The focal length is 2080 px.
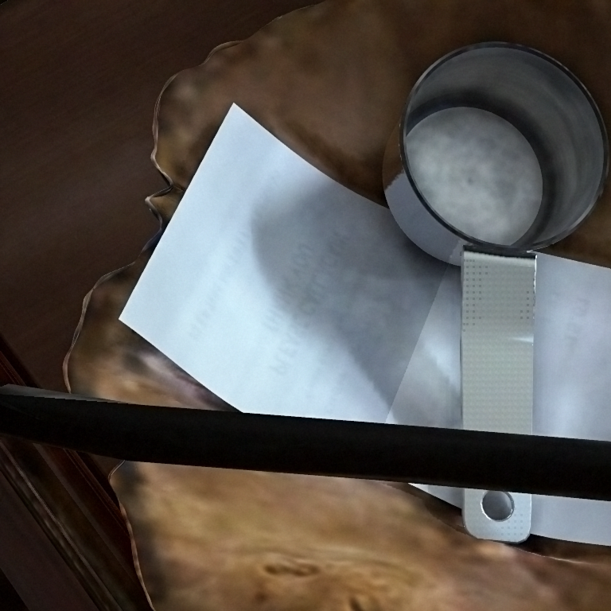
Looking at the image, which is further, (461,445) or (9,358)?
(9,358)

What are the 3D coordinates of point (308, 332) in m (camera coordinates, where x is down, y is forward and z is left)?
(0.006, 0.492, -0.001)

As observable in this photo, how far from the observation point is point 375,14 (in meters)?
0.534

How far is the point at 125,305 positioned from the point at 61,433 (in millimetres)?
287

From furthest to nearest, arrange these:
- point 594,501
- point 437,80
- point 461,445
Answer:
point 437,80, point 594,501, point 461,445

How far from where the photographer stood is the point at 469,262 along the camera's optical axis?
0.484 m

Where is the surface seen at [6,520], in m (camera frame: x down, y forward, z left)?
(0.061, 0.587, 0.084)

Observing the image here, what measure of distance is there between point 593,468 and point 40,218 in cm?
40.5

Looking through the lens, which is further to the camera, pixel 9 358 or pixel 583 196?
pixel 9 358

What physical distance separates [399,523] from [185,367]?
59mm

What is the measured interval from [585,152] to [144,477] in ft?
0.460

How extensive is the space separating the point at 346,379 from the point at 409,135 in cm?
7.0

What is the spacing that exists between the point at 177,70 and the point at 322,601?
0.216m

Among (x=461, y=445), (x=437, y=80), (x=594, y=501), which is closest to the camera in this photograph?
(x=461, y=445)

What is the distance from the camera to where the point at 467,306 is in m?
0.482

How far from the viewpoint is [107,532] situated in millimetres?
485

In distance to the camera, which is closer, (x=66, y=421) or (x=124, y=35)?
(x=66, y=421)

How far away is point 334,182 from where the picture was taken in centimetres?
52.2

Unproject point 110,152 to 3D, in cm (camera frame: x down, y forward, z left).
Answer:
(-4.3, 58.1, 5.4)

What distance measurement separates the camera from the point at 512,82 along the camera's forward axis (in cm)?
51.4

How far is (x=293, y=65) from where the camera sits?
52.7cm

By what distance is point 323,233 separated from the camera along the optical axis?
512mm

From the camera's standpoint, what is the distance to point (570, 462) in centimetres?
17.9
